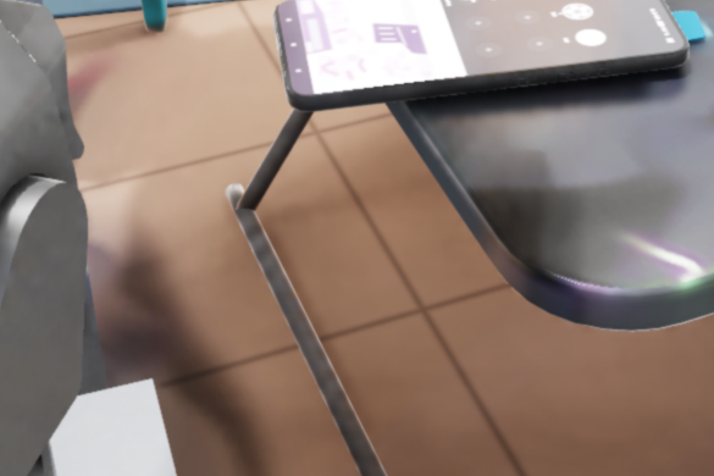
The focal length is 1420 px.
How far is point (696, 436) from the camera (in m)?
1.235
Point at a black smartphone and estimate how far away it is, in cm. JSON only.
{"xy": [338, 56], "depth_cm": 57.2}
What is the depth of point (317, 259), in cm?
143.4
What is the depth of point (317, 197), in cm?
151.5
